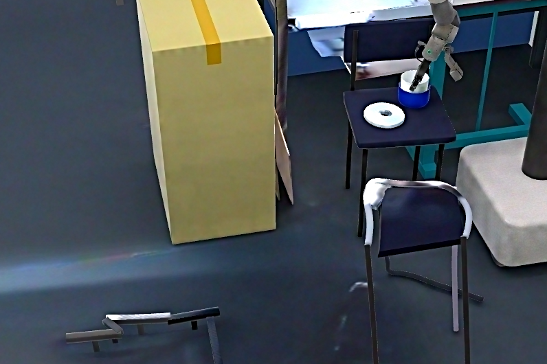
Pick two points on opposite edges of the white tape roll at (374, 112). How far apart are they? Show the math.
Real span ≈ 14.8 cm
Edges: (364, 113), (404, 117)
Span in pixels = √((404 − 364)² + (117 − 113)²) = 40 px
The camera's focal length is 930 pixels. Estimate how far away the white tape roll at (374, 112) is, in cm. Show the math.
Distance from the camera = focal length × real span ÷ span in pixels = 930 × 14.8 ÷ 40 = 344.1 cm
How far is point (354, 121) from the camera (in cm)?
342.3
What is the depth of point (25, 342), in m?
3.322
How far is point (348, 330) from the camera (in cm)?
327.1
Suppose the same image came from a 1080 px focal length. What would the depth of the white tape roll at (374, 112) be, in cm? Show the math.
Distance from the camera = focal length × real span ÷ span in pixels = 1080 × 14.8 ÷ 40 = 399.6 cm
